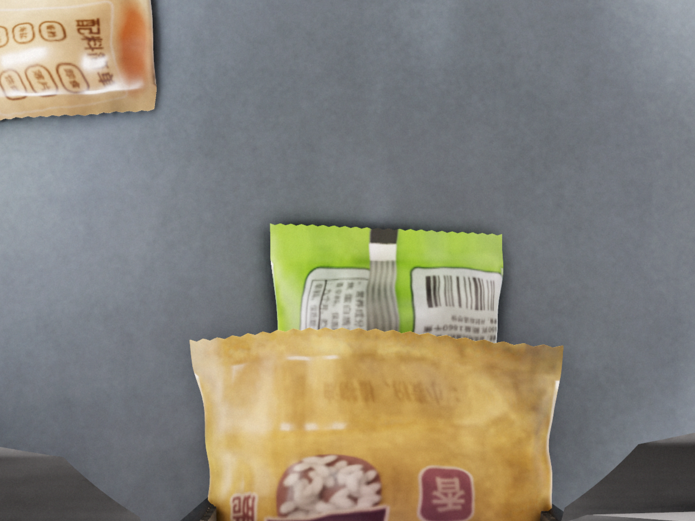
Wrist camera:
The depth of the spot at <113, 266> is 170 millimeters.
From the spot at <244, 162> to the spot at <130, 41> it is 58 millimeters.
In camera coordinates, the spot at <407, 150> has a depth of 176 millimeters.
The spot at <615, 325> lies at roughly 167 millimeters from the camera.
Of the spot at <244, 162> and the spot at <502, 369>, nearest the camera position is the spot at <502, 369>.
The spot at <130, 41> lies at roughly 172 millimeters from the camera.
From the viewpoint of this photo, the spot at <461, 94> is 178 millimeters away.
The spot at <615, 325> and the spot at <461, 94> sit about 97 millimeters from each other.
